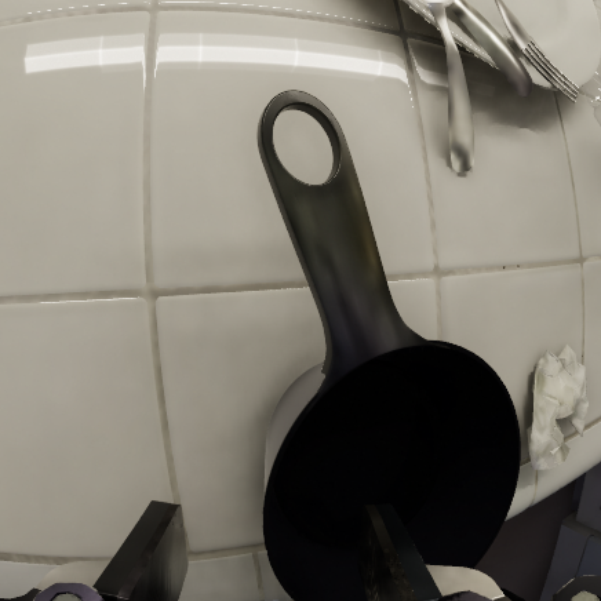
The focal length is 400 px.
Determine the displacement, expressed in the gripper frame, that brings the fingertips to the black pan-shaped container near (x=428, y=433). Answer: I'd say 2.3 inches to the right, 0.2 inches up and 2.0 inches forward.
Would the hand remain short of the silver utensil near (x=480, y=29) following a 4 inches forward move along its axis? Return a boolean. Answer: False
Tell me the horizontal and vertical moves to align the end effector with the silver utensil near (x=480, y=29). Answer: Adjust 3.6 inches to the right and 6.9 inches up.
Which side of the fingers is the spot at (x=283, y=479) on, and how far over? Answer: My estimate is 0.1 inches to the right.
